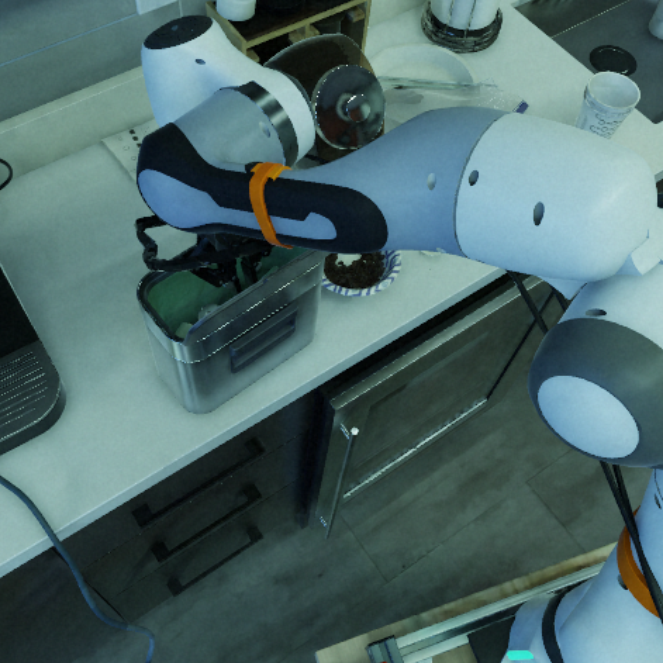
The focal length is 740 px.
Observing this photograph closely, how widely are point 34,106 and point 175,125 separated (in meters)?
0.691

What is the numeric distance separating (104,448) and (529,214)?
74.4 cm

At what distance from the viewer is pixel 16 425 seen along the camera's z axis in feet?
3.259

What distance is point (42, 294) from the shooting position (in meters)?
1.145

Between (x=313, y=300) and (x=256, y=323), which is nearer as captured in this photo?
(x=256, y=323)

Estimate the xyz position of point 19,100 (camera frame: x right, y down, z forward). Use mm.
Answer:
(-501, -370, 1171)

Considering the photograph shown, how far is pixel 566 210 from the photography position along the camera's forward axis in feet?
1.548

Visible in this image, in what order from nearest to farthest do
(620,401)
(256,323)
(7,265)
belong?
(620,401)
(256,323)
(7,265)

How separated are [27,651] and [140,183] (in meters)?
1.043

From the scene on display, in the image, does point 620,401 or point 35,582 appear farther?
point 35,582

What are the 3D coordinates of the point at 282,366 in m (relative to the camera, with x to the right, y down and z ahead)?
(-0.074, 0.053, 1.114)

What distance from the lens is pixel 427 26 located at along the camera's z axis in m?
1.497

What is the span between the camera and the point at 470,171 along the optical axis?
504mm

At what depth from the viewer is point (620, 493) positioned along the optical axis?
2.106 ft

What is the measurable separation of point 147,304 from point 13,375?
0.266m

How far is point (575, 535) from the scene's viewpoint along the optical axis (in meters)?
1.902

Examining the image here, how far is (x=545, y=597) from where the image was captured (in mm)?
1000
